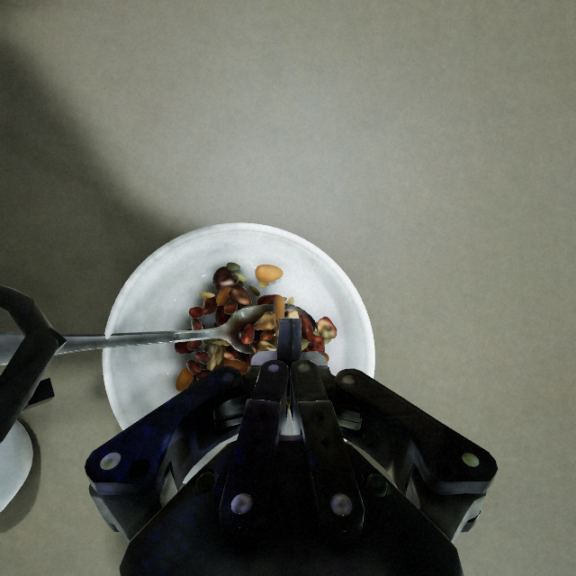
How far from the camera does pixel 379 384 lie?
129 mm

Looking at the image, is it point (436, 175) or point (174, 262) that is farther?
point (436, 175)

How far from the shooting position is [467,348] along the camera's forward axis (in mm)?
280

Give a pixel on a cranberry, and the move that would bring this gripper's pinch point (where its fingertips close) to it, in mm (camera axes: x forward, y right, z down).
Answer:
(210, 306), offset (55, -57, -12)

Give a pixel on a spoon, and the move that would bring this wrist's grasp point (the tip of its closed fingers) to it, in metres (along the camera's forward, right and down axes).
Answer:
(225,330), offset (0.040, -0.043, 0.004)

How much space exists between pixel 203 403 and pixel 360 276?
0.182 m

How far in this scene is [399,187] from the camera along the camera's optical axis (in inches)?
10.48

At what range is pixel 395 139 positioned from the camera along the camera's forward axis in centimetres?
26.3

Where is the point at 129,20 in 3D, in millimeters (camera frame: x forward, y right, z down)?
(244, -118, -199)

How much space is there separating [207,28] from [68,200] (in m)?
0.167

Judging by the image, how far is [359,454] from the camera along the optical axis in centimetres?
10.5

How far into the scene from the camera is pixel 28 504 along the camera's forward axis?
0.265 meters

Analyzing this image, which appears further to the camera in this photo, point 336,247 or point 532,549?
point 532,549

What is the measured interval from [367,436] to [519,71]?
1.025ft

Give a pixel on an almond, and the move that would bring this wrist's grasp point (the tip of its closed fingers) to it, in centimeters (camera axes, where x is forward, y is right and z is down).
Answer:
(277, 273), offset (4.8, -0.8, -3.5)

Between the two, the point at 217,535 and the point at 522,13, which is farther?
the point at 522,13

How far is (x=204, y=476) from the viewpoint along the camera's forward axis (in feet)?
0.325

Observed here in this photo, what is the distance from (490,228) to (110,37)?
33.1cm

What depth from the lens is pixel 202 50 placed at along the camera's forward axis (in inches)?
9.81

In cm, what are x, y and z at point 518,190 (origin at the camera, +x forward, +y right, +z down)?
(27.3, 19.1, -8.1)
